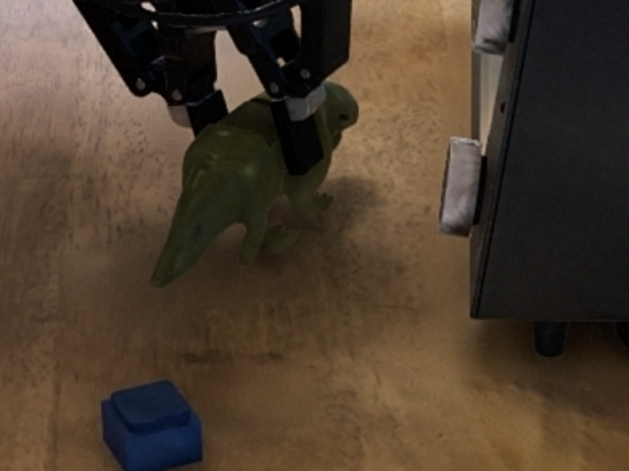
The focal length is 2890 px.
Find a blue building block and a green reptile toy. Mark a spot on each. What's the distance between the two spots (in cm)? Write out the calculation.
Blue building block: pixel (164, 425), depth ~ 116.2 cm
Green reptile toy: pixel (248, 150), depth ~ 128.3 cm
Difference in the image plane ~ 11.4 cm
Depth difference = 128.3 - 116.2 = 12.1 cm
Total distance = sqrt(difference in the image plane**2 + depth difference**2) = sqrt(11.4**2 + 12.1**2) = 16.6 cm
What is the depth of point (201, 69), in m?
1.32
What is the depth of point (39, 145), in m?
1.41
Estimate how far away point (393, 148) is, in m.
1.42
